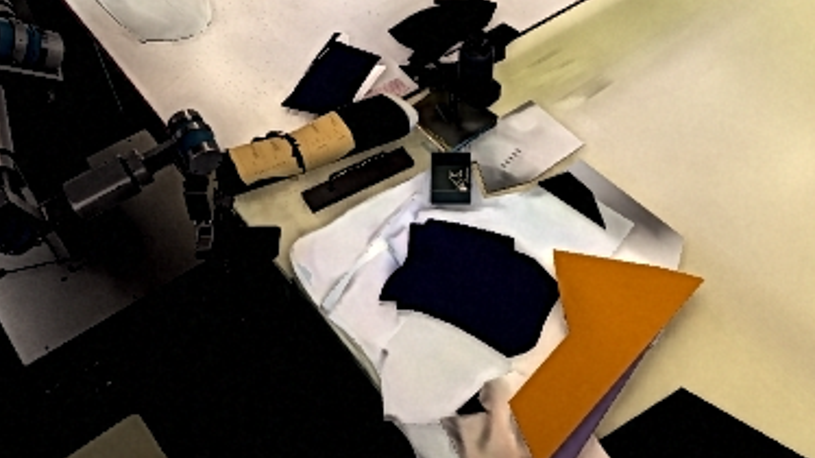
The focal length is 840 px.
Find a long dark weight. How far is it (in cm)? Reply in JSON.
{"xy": [362, 179], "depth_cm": 186.7}
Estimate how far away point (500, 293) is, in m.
1.694
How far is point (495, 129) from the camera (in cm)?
200.5
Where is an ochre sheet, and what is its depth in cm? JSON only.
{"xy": [609, 295], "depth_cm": 167.2}
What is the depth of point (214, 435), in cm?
231.6
